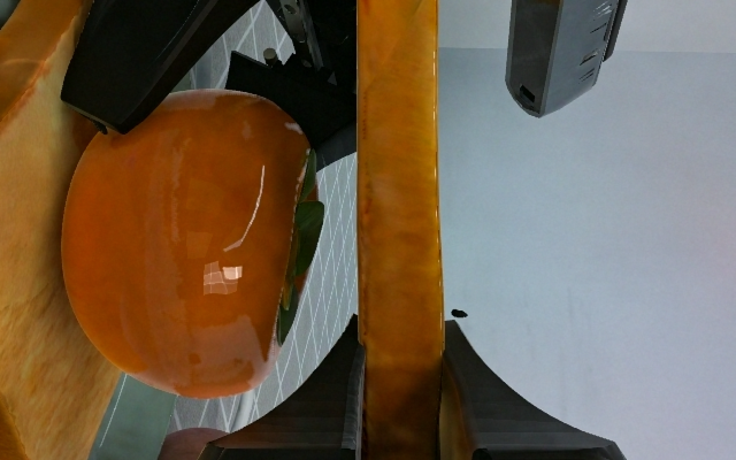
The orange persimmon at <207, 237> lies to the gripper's left.
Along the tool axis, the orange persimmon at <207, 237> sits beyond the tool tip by 0.9 cm.
